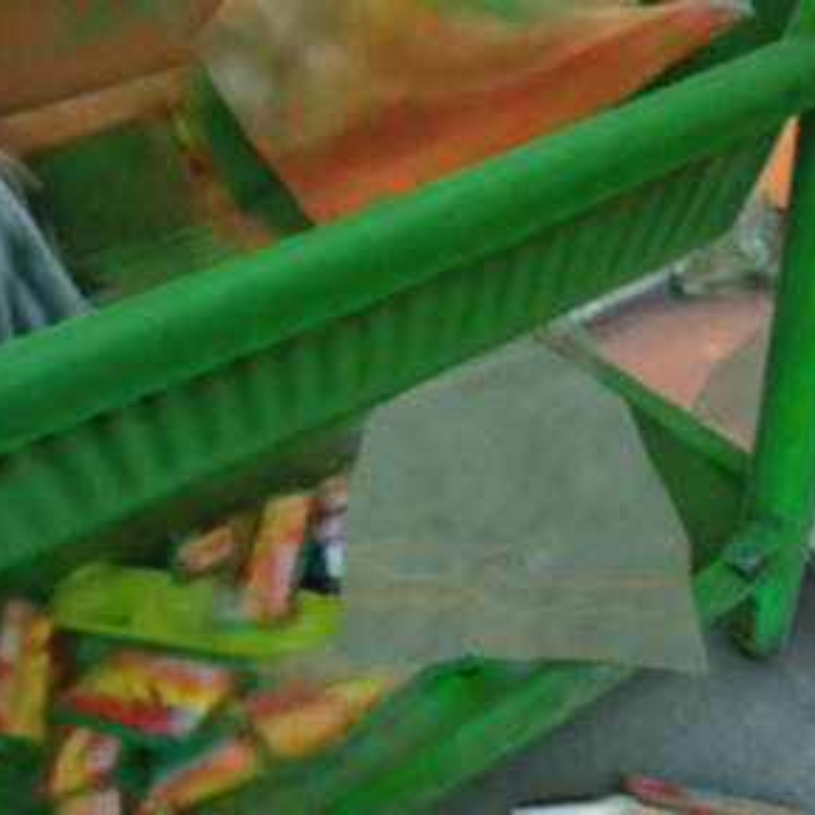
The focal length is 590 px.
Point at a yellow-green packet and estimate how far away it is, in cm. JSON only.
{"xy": [205, 601], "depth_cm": 24.6}
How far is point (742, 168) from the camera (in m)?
0.12
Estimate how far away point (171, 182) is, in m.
0.23
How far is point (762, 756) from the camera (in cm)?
19.1
